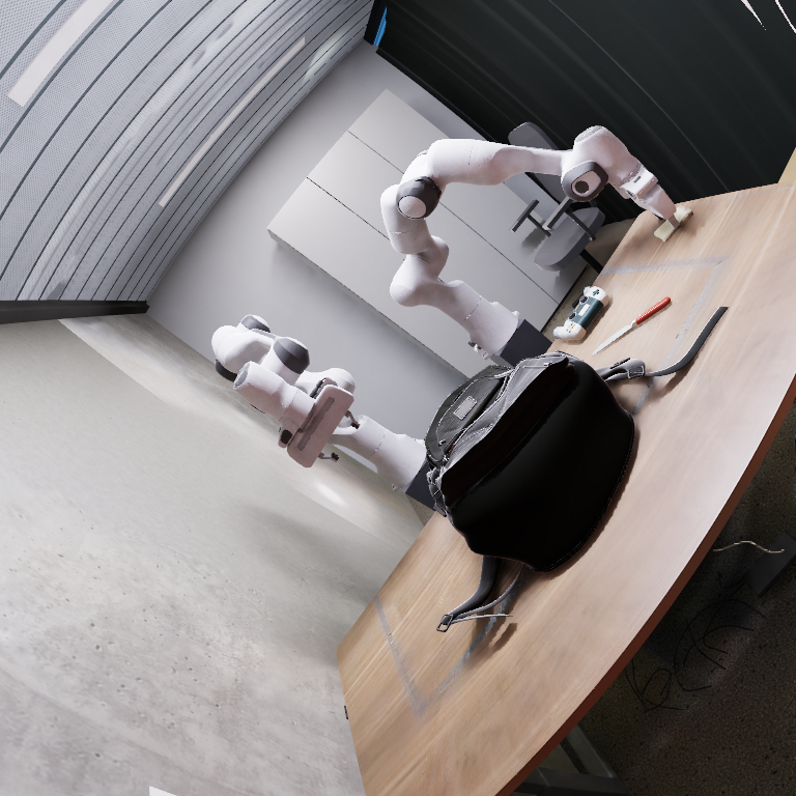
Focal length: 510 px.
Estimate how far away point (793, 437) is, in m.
1.455
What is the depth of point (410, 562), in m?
1.198
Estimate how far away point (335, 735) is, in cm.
90.5
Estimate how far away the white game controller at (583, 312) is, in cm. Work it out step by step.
Actual size ≈ 15.2 cm
Opposite edges: (563, 339), (601, 289)
Size in the image = √((601 − 563)² + (339 − 289)²) = 63 px
Distance from the camera = focal length × actual size ÷ size in the image = 510 × 15.2 ÷ 63 = 123.0 cm
